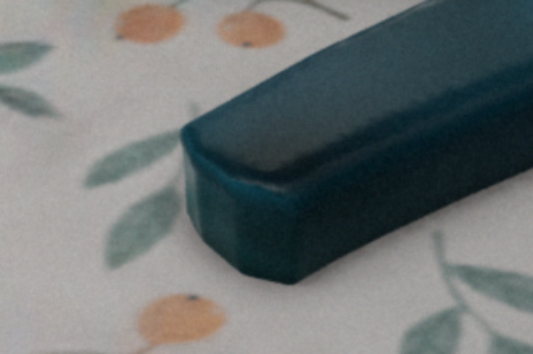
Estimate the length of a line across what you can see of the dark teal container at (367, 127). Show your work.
Real size: about 5.9 cm
Edges: (425, 1), (506, 179)
Size in the image = sqrt((506 - 425)^2 + (179 - 1)^2) = 196 px
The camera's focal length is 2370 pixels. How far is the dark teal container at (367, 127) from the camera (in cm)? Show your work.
Distance = focal length * real size / size in the image = 2370 * 5.9 / 196 = 71.3 cm
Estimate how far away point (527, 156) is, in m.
0.690
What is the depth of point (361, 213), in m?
0.657
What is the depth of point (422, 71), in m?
0.674
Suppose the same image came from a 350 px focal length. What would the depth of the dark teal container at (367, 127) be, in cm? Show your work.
Distance = focal length * real size / size in the image = 350 * 5.9 / 196 = 10.5 cm
